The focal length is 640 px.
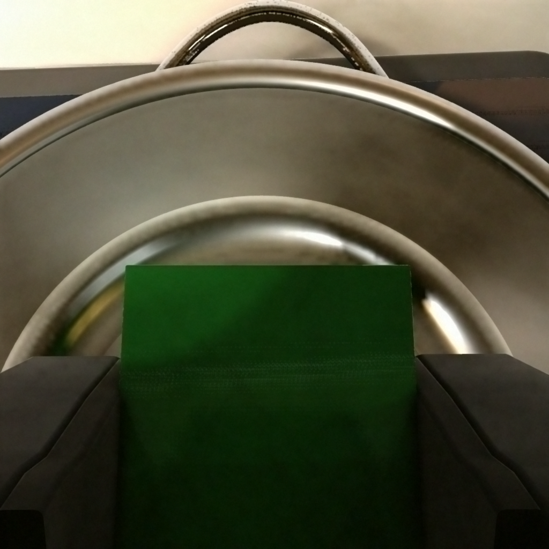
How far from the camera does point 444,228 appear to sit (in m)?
0.12

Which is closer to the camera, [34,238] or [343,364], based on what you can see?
[343,364]

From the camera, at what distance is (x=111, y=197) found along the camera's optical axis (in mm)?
119

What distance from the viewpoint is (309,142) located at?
0.371 ft

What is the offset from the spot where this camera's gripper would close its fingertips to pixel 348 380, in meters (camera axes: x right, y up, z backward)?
(0.007, 0.009, 0.018)

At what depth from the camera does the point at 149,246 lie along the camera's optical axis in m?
0.14

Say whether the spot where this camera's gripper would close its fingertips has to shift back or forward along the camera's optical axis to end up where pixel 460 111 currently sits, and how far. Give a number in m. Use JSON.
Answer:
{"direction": "forward", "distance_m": 0.021}

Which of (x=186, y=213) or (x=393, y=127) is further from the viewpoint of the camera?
(x=186, y=213)

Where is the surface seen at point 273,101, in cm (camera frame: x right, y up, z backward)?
(0.0, 2.7, -10.0)

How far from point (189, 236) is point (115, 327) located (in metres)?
0.03

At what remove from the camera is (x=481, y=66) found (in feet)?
0.51

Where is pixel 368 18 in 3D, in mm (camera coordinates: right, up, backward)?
(24, 65, -163)

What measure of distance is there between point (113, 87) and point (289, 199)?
51 mm

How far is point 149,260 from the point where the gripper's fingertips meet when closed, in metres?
0.07

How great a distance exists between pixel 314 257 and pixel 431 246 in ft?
0.08

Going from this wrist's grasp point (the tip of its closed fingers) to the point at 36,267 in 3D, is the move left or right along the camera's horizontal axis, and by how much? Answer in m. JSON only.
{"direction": "left", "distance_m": 0.044}

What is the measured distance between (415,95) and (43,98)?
0.10 meters

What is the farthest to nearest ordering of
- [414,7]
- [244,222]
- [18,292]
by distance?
[414,7], [244,222], [18,292]

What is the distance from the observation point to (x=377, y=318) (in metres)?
0.06

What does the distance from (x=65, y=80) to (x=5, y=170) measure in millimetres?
68

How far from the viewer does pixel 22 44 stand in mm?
159

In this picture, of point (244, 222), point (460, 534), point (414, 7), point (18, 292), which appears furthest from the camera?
point (414, 7)

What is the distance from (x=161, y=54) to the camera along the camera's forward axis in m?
0.16

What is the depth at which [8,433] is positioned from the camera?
0.05 metres

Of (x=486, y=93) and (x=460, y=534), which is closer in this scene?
(x=460, y=534)

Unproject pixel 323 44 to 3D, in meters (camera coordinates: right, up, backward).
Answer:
(0.012, 0.058, -0.161)

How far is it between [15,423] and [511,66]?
146 millimetres
